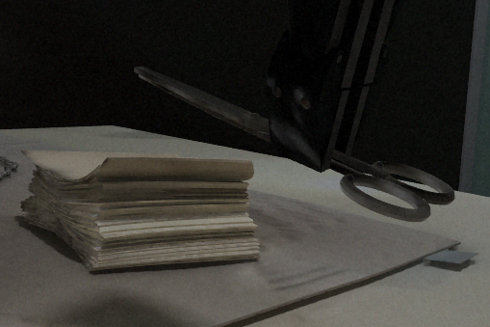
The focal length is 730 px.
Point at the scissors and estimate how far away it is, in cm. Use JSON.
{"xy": [444, 198], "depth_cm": 30.4}
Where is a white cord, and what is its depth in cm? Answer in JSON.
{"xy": [8, 168], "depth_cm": 81.8}
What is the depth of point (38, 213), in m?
0.57
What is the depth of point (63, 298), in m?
0.42
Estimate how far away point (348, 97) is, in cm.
31.8
